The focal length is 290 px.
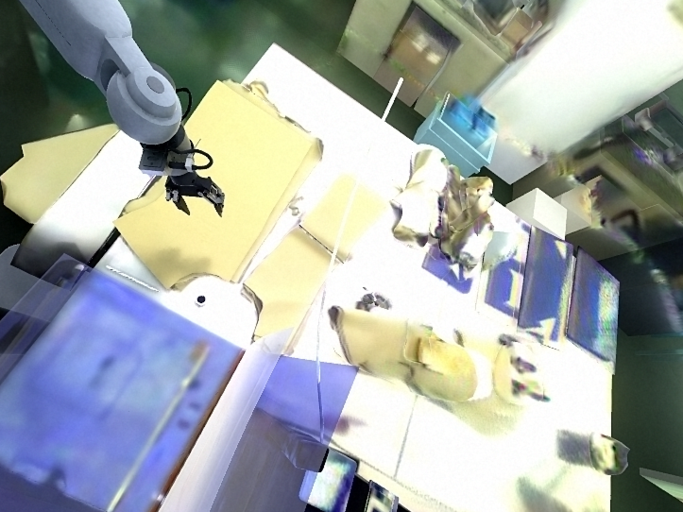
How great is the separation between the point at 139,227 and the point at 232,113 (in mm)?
498

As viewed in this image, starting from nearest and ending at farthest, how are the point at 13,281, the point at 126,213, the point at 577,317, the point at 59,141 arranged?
the point at 126,213 < the point at 59,141 < the point at 13,281 < the point at 577,317

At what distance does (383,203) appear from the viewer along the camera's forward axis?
114.3 centimetres

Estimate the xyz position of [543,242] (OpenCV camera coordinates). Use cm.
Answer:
(95.1, -5.0, 148.1)

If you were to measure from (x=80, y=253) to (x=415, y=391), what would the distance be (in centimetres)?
105.8

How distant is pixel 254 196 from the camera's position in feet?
3.032

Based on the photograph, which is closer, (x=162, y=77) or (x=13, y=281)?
(x=162, y=77)

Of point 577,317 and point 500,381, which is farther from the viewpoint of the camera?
point 577,317

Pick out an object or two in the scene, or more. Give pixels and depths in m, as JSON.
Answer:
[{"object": "tan sheet", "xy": [57, 155], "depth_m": 0.844}]

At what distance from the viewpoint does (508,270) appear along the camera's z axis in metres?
1.311

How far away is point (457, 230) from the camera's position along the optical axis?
1.158 metres

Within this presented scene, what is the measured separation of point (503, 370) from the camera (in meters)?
1.070

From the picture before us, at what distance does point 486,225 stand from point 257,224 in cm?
88.7

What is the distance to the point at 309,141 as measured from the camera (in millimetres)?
1100

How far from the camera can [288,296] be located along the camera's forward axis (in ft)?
2.788

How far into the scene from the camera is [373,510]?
423 millimetres

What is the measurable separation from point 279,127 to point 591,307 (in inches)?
64.09

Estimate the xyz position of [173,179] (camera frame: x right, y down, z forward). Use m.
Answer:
(-0.328, -0.146, 0.553)
